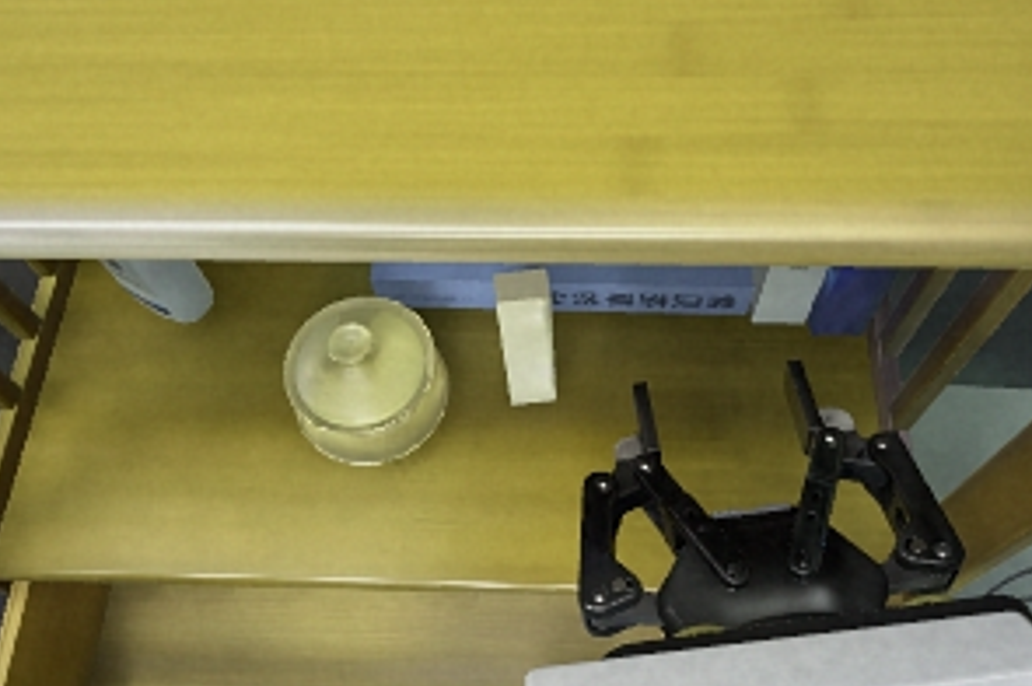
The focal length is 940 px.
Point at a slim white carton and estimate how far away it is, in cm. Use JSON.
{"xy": [516, 327], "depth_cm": 53.0}
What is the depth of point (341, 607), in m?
0.70
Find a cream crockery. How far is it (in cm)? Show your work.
Location: (358, 372)
Edge pixels: (298, 367), (425, 367)
Size in the image = 425 - 298 = 127 px
Real size ≈ 7.8 cm
Depth = focal length × real size / size in the image = 940 × 7.8 / 127 = 57.7 cm
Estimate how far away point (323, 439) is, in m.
0.60
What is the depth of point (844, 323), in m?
0.62
